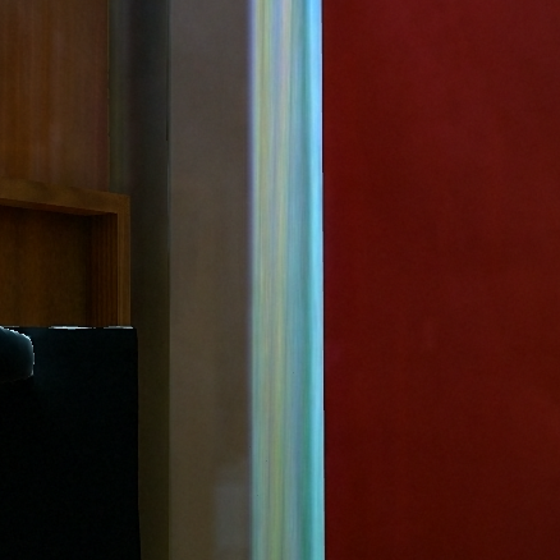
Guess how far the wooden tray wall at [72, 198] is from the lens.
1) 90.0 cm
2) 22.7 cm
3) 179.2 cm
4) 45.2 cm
4)

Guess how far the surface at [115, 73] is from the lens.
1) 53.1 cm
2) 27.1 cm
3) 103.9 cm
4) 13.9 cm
1)

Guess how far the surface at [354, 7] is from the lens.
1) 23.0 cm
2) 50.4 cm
2)

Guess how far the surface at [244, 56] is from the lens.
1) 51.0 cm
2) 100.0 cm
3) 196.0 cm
1)

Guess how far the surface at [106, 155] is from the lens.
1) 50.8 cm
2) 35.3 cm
1)

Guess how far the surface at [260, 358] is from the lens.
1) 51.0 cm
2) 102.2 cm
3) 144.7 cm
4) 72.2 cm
1)

